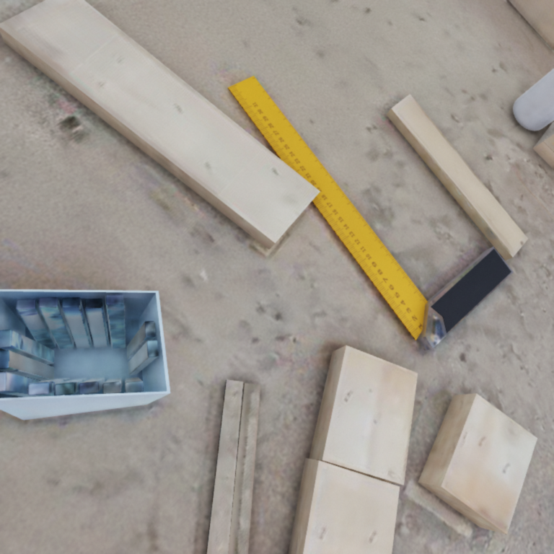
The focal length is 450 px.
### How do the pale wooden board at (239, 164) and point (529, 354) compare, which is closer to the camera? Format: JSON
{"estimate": "pale wooden board at (239, 164)"}

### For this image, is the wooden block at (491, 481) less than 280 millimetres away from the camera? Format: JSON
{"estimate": false}

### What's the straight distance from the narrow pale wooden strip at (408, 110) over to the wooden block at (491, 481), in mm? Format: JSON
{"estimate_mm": 419}

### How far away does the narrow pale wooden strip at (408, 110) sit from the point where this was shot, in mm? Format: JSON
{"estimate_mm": 550}

